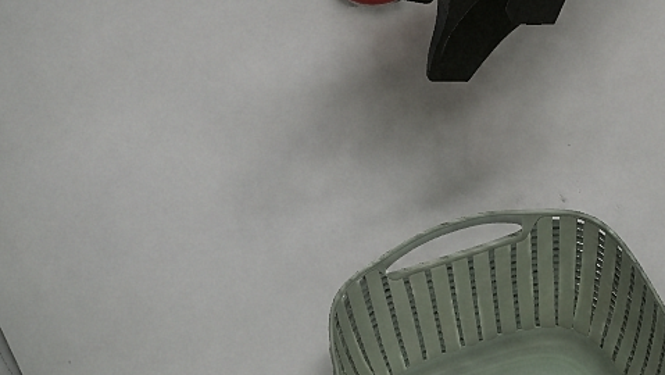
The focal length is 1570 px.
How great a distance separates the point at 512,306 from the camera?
2.610 ft

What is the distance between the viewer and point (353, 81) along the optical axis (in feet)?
3.050

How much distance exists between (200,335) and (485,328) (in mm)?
153

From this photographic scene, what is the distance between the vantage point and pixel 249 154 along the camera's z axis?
907mm

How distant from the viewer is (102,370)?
0.836 meters

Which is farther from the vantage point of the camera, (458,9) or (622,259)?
(622,259)

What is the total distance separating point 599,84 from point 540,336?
17.4 centimetres

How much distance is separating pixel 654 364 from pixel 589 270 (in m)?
0.057

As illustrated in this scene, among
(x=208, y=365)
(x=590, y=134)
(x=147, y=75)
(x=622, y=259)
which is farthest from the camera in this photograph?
(x=147, y=75)

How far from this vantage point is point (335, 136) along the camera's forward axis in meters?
0.907

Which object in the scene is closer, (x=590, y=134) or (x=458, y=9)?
(x=458, y=9)

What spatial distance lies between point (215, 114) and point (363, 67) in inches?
3.61

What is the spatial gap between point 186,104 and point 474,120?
171 millimetres

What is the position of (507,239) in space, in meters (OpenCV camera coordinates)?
(0.084, 0.025, 0.759)

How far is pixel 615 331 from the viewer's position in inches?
30.69

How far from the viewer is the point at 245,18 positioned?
0.967 metres

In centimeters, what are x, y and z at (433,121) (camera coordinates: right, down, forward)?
(5.8, -3.8, 90.6)

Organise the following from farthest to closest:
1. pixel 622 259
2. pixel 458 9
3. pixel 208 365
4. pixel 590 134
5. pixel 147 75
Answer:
pixel 147 75 > pixel 590 134 > pixel 208 365 > pixel 622 259 > pixel 458 9

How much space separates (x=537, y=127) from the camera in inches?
35.25

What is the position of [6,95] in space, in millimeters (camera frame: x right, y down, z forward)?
(-196, -56, 953)

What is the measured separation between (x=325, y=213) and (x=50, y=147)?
6.78 inches

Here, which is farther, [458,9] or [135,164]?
[135,164]

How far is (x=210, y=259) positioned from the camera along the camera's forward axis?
0.869 m
